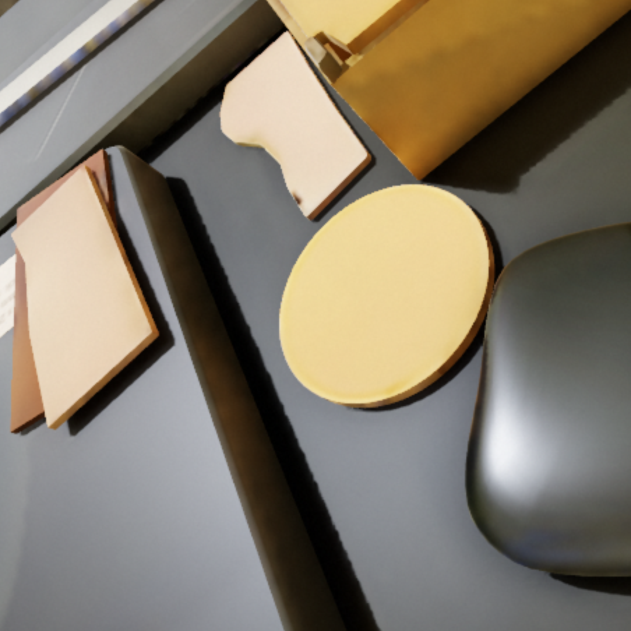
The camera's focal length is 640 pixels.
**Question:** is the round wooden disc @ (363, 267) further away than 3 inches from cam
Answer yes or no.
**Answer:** Yes.

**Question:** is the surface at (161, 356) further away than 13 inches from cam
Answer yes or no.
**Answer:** No.

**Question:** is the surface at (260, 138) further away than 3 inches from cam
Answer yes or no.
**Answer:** Yes.

